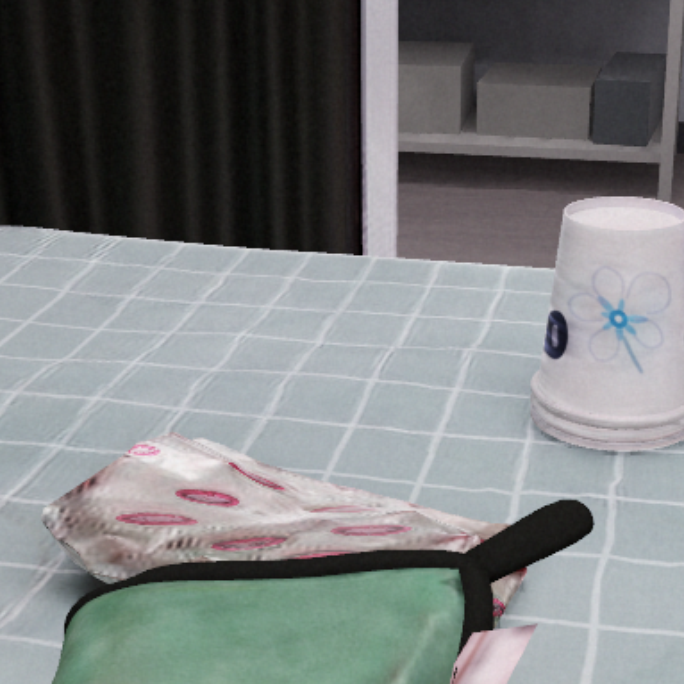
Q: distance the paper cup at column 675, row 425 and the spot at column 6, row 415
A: 29.2cm
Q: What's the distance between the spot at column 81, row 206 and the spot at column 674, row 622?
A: 67.3cm
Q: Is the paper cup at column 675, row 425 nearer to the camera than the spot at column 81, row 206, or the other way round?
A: the paper cup at column 675, row 425
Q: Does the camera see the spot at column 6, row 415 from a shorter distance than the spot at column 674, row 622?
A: no
